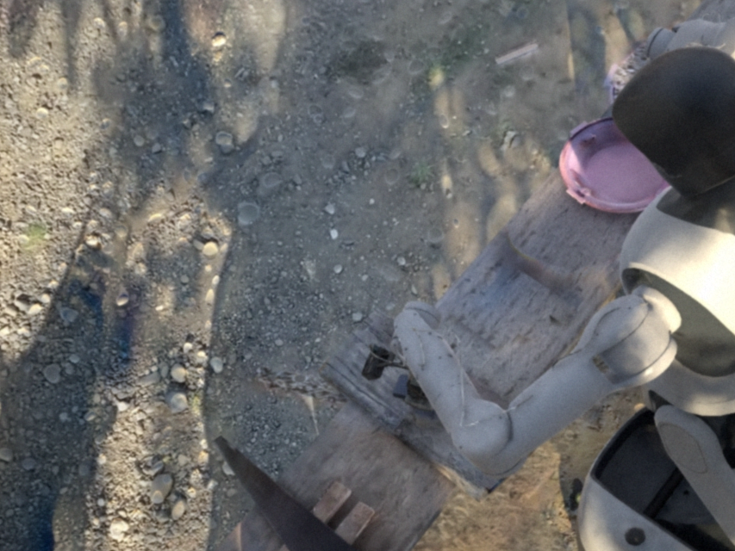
[request] What depth would a depth sensor at the camera report for the handsaw at <298, 523>?
A) 3.38m
B) 2.14m
[reply] B) 2.14m
[request] Camera distance of the spot at <386, 303>?
A) 3.33m
B) 5.29m
[reply] A) 3.33m
[request] Depth reading at the spot at <57, 549>?
A) 3.04m
B) 0.71m
C) 1.47m
[reply] A) 3.04m
[request] what is distance of the spot at <628, 527> to the camera
A) 9.06m
B) 5.85m
C) 3.78m
D) 2.44m
[reply] D) 2.44m
[request] Which one's further back, the spot at <619, 466> or the spot at <401, 341>?
A) the spot at <619, 466>
B) the spot at <401, 341>
[reply] A) the spot at <619, 466>
